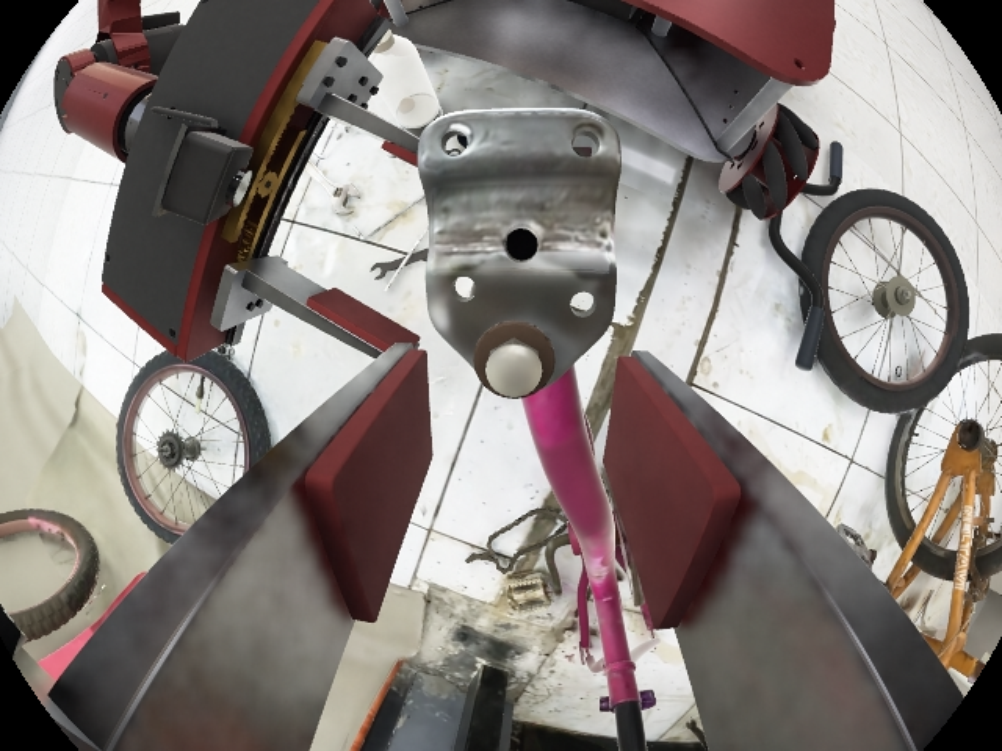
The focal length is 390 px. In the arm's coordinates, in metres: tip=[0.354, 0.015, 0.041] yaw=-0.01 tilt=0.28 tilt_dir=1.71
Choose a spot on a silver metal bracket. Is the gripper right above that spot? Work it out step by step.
Silver metal bracket: at (506, 179)
Going straight down, the gripper lands at: (523, 394)
Error right in the image ≈ -0.005 m
Error up in the image ≈ 0.055 m
Image right, in the arm's axes = (cos(yaw), sin(yaw)) = (cos(-0.01), sin(-0.01)) = (1.000, -0.010)
Image up, in the arm's axes = (-sin(yaw), cos(yaw)) = (0.010, 1.000)
Move = error right × image right + error up × image up = -0.005 × (1.000, -0.010) + 0.055 × (0.010, 1.000) = (-0.004, 0.055) m
Target = tip + move = (0.354, 0.015) + (-0.004, 0.055) = (0.350, 0.070) m
Length of the move = √((-0.004)² + 0.055²) = 0.055 m
Lined up (within 0.02 m)? 0.055 ≥ 0.02, so no
